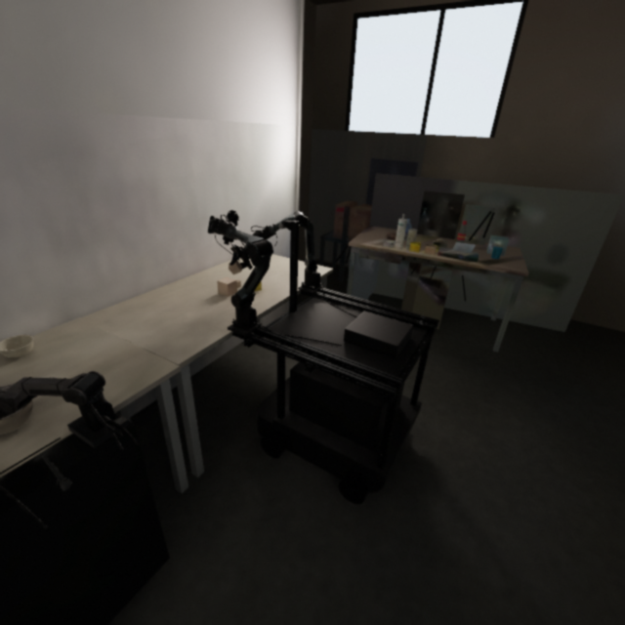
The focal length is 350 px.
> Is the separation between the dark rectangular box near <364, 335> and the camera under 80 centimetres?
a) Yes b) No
b
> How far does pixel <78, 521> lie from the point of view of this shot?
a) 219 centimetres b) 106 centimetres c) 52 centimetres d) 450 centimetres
b
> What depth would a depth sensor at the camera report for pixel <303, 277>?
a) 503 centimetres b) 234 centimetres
b
